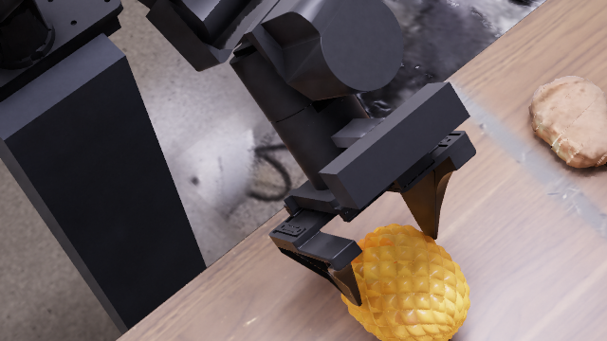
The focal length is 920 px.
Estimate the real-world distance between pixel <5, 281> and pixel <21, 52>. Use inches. 38.8 in
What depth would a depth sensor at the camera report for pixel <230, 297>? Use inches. 29.5 in
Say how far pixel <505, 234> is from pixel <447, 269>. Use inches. 4.4 in
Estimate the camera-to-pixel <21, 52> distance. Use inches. 33.2 in
